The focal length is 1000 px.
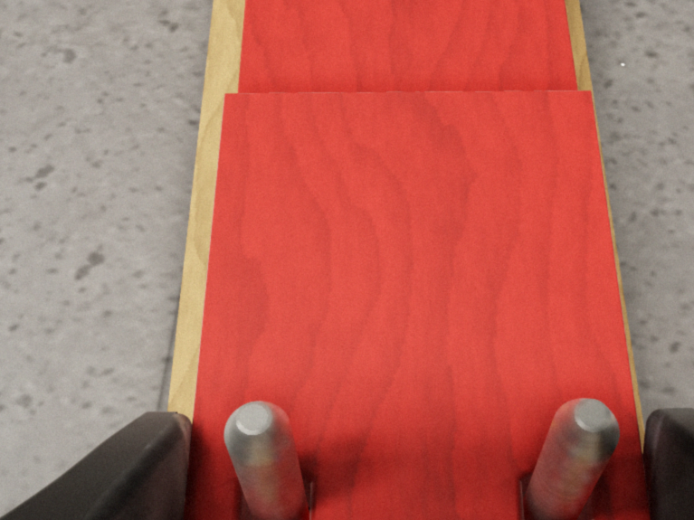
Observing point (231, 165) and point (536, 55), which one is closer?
point (231, 165)

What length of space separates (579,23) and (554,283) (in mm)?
109

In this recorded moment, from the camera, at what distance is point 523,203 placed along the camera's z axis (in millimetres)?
141

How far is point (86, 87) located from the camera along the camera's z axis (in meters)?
0.231

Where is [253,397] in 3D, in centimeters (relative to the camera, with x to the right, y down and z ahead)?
(-1.2, 1.7, 12.8)

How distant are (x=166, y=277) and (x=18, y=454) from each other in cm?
4.4

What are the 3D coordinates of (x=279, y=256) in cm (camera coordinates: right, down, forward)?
(-0.9, 0.0, 13.8)

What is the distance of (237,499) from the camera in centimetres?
12.1

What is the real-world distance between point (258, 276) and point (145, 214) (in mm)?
82

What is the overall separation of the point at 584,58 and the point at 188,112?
0.089 m

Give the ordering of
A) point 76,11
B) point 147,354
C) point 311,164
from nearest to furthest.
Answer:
point 311,164 → point 147,354 → point 76,11

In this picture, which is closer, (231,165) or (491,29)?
(231,165)

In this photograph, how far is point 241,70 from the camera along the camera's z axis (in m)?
0.168

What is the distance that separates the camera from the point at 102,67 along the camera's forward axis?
9.21 inches

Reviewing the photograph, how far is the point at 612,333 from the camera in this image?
130 millimetres

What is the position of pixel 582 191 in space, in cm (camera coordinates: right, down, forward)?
(3.4, -1.0, 14.2)

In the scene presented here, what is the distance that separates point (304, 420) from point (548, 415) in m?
0.031

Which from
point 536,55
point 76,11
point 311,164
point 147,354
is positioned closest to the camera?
point 311,164

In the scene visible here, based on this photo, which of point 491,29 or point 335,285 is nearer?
point 335,285

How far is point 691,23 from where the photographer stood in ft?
0.776

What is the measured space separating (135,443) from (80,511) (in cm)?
1.8

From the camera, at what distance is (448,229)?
139 millimetres

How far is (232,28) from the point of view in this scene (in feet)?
0.743
